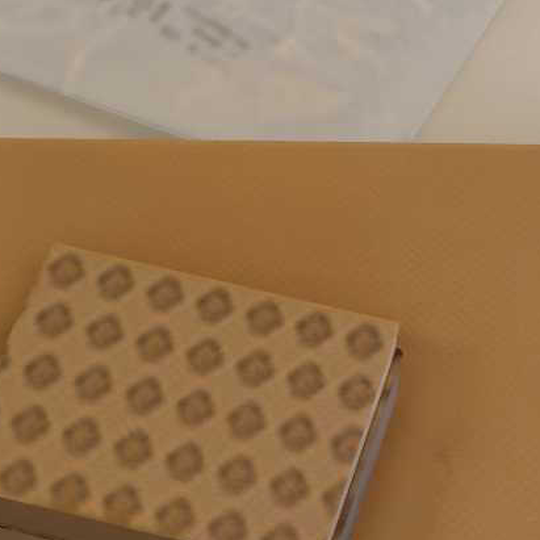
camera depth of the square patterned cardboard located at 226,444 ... 39.8 in
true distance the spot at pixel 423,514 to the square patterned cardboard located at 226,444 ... 2.6 in
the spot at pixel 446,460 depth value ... 41.6 in
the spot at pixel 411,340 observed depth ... 42.9 in
